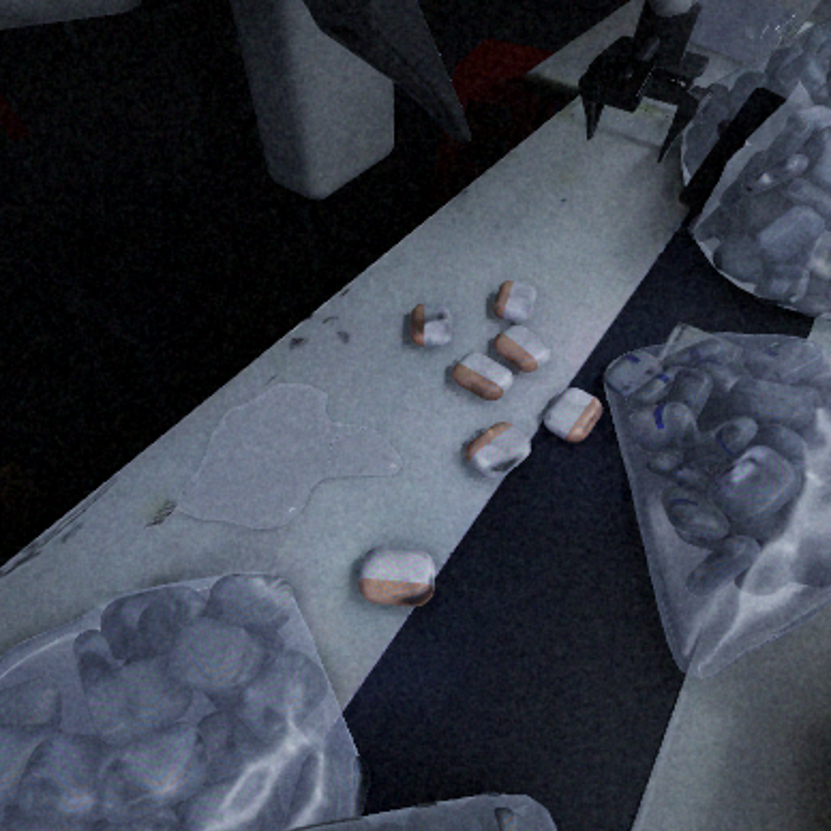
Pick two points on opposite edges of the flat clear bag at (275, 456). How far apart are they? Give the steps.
Actual size: about 16.9 cm
Edge pixels: (178, 501), (346, 424)
Size in pixels = sqrt((346 - 178)^2 + (501 - 424)^2) = 185 px
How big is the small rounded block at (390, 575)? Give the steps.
Actual size: about 6.0 cm
Edge pixels: (360, 573), (434, 579)
Size in pixels = sqrt((434 - 360)^2 + (579 - 573)^2) = 74 px
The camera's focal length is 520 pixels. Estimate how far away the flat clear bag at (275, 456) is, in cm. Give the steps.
Distance from the camera = focal length * actual size / size in pixels = 520 * 16.9 / 185 = 47.5 cm
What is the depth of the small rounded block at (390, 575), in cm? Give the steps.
Distance from the camera = focal length * actual size / size in pixels = 520 * 6.0 / 74 = 42.2 cm
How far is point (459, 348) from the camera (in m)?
0.59
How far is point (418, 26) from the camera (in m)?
0.19
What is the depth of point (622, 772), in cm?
36.4
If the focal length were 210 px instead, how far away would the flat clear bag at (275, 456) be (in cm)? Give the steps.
Distance from the camera = focal length * actual size / size in pixels = 210 * 16.9 / 185 = 19.2 cm
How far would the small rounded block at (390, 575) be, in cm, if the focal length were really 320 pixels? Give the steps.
Distance from the camera = focal length * actual size / size in pixels = 320 * 6.0 / 74 = 25.9 cm
